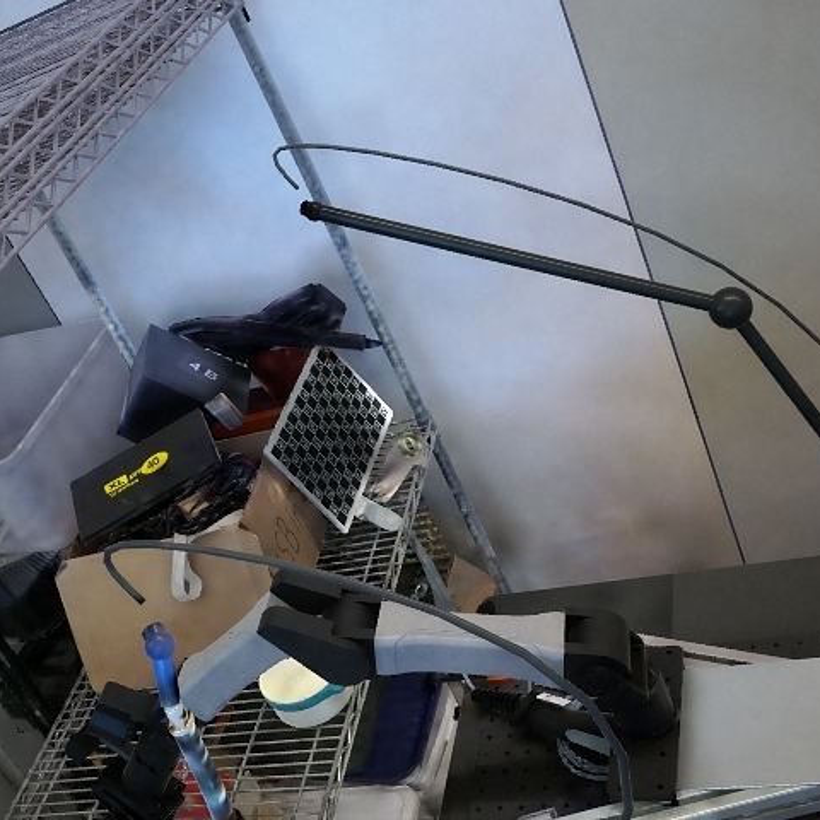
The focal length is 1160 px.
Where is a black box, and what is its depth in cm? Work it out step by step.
Pixel: (110, 489)
Endpoints: (75, 515), (211, 436)
Apparent size = √((211 − 75)² + (515 − 436)²) = 157 px
Physical size ≈ 25.4 cm
Distance = focal length × physical size / apparent size = 1160 × 25.4 / 157 = 187.7 cm
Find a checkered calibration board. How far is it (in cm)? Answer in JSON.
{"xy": [328, 445], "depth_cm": 192.0}
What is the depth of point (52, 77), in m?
1.266
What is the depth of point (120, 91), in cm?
138.5
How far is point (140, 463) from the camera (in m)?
1.884
